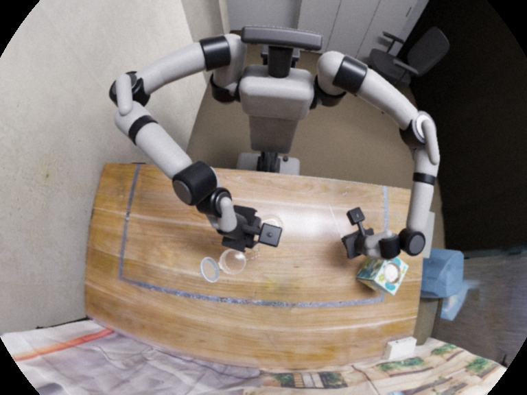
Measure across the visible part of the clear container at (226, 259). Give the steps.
Physical size: about 7.6 cm
Edges: (223, 251), (232, 274)
Size in pixels = sqrt((232 - 223)^2 + (274 - 251)^2) = 25 px
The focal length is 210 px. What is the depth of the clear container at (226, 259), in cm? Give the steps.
Depth = focal length * physical size / size in pixels = 210 * 7.6 / 25 = 63.8 cm
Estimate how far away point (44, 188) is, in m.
0.43
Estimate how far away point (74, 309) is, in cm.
52.7
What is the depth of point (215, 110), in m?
1.84
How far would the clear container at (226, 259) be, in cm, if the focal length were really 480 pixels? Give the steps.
Depth = focal length * physical size / size in pixels = 480 * 7.6 / 25 = 145.9 cm
